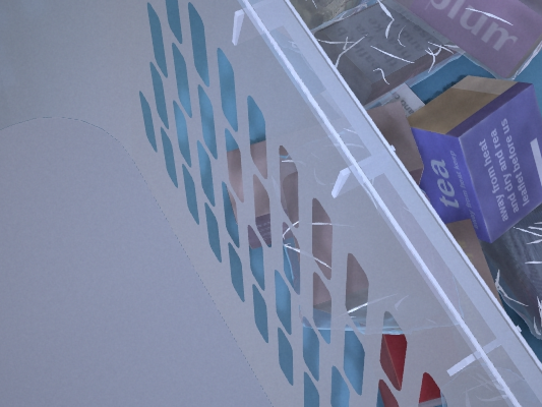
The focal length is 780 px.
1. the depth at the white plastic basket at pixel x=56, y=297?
26.2 cm.
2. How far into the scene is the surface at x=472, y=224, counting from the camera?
26.4 cm.
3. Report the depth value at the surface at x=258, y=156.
24.6 cm.
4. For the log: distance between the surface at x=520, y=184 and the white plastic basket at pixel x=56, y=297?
16.1 cm.
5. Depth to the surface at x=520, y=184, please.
26.3 cm.
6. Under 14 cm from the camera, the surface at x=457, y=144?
No.
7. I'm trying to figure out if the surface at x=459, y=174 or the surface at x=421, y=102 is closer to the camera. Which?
The surface at x=459, y=174.
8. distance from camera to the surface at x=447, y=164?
25.7 cm.
